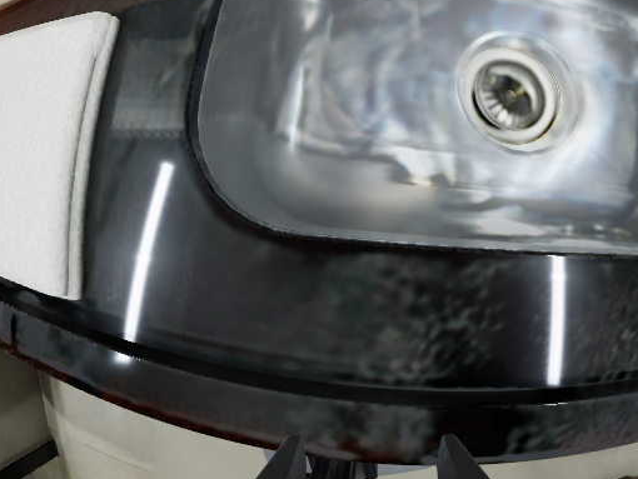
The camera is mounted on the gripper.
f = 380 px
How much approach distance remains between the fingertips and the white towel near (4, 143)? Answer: That'd be 5.3in.
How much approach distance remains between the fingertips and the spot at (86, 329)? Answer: That'd be 4.0in.
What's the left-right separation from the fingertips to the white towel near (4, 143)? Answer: Roughly 10.8in to the left for the white towel near (4, 143).
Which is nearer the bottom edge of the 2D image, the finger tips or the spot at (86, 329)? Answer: The finger tips are closer to the bottom edge than the spot at (86, 329).
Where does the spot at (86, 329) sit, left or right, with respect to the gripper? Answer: Confirmed: left.
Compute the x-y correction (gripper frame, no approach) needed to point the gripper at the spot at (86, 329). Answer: To line the gripper up with the spot at (86, 329) in its own frame, it should move 7.5in to the left and 2.2in down.
